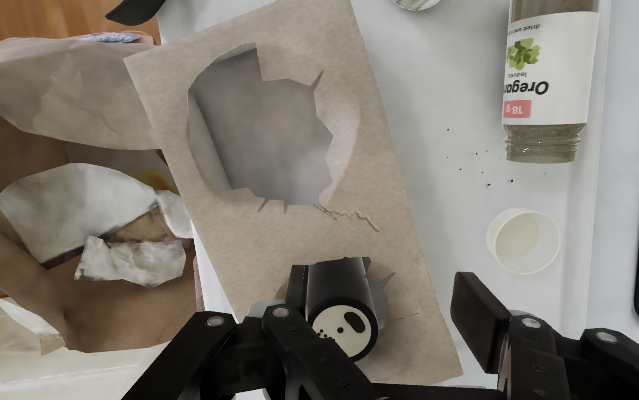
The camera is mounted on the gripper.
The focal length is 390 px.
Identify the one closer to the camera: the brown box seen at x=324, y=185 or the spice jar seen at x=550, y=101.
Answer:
The spice jar
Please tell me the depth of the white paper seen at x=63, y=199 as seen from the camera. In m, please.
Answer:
Around 0.451 m
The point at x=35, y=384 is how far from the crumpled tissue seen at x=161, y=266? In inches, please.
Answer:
Around 21.0 in
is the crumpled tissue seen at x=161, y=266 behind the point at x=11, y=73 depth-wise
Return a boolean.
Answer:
True
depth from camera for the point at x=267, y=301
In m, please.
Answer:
Around 0.134 m
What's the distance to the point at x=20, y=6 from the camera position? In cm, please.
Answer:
Around 113.7 cm
